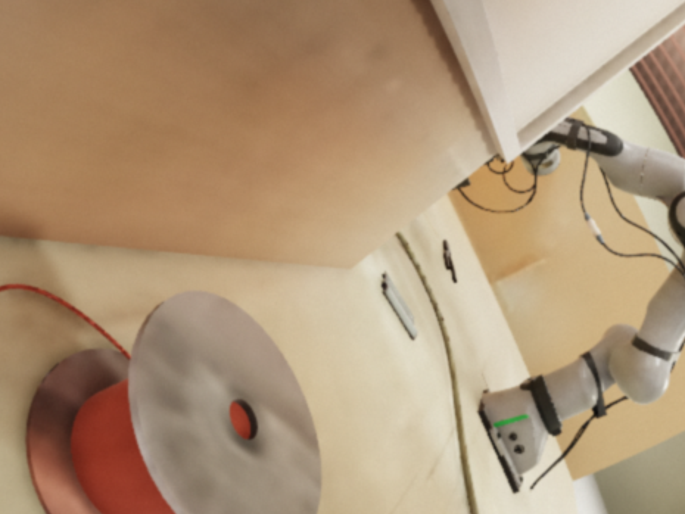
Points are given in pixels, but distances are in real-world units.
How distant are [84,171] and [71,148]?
0.78 inches

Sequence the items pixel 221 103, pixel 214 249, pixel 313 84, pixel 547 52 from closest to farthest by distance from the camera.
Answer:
pixel 221 103 → pixel 313 84 → pixel 214 249 → pixel 547 52

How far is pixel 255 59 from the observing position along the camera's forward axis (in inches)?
8.93

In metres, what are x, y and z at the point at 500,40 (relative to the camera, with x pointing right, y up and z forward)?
(0.117, 0.162, 0.350)

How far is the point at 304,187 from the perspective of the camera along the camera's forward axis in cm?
38.1

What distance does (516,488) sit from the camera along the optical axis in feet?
3.176

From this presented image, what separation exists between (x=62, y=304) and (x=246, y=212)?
158mm

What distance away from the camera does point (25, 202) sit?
20.7 centimetres

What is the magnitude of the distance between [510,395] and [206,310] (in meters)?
0.950

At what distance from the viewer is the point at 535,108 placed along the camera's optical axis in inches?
21.42

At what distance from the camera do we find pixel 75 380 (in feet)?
0.715

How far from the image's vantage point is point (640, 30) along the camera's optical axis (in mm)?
511

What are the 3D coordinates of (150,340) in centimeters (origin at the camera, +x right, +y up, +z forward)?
(-6.9, -3.0, 17.6)

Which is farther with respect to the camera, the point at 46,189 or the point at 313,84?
the point at 313,84

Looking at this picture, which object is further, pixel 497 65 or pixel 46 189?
pixel 497 65

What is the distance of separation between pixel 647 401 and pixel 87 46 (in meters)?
1.042

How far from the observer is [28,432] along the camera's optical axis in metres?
0.182

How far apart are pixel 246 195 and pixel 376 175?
0.146 metres

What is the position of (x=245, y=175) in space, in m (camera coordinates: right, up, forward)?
(-0.061, 0.050, 0.315)

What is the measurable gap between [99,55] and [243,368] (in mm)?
143

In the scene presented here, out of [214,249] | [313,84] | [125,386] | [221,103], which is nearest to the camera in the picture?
[125,386]

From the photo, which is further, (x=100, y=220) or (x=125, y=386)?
(x=100, y=220)

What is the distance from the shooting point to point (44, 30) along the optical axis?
0.470ft
